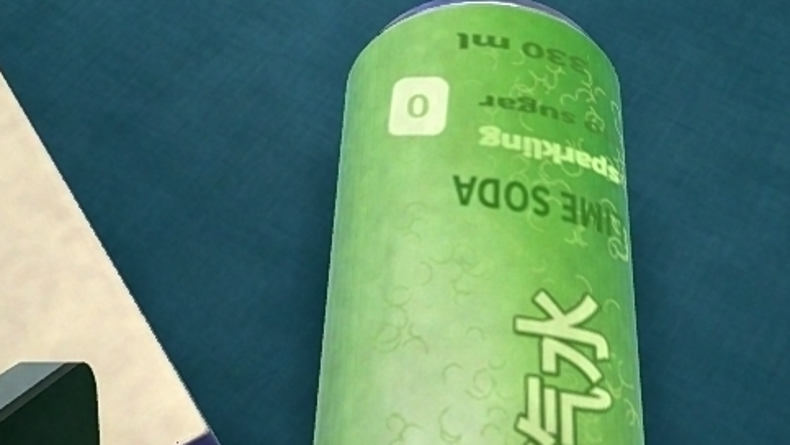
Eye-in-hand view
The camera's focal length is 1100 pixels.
1. Operator check: the surface at (682,326) left or right of TCP?
right
2. how far ahead along the gripper direction is the green drink can at (430,364)
A rough figure will do.
about 4 cm
3. Estimate how much forward motion is left before the fingertips draw level with the surface at (463,313). A rough figure will do.
about 4 cm
4. what is distance of the surface at (682,326) to the camera
A rough figure will do.
about 23 cm
